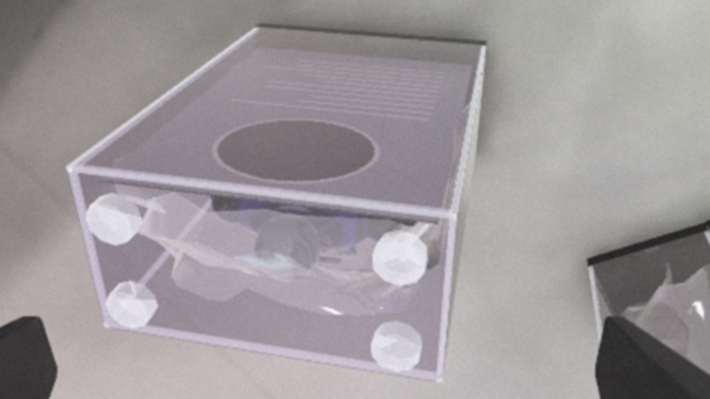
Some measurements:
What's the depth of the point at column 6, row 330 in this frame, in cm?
10.8 cm
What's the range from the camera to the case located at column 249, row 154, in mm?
143 mm
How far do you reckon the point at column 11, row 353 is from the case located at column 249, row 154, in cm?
6.0 cm
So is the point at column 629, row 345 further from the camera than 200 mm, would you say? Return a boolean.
false
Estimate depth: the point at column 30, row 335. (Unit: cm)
11.3 cm
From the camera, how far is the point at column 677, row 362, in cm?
9.0 cm
